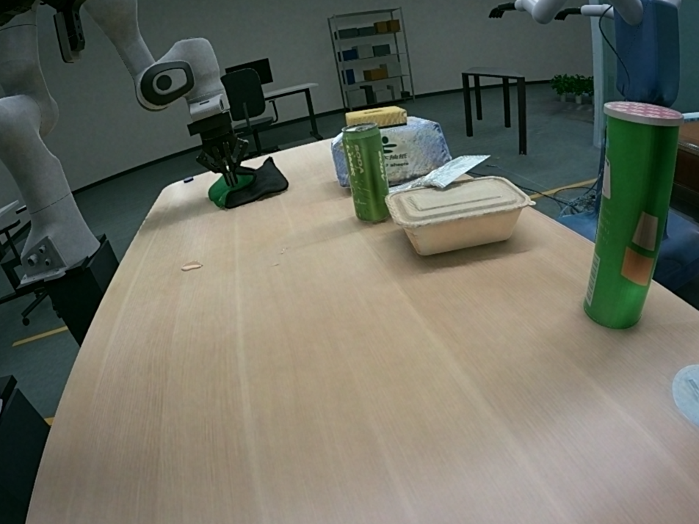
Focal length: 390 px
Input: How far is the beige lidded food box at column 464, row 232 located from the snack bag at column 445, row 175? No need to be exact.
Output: 11 cm
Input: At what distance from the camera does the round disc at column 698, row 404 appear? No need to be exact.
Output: 21 cm
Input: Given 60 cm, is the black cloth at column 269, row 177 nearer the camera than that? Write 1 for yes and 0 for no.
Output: 0
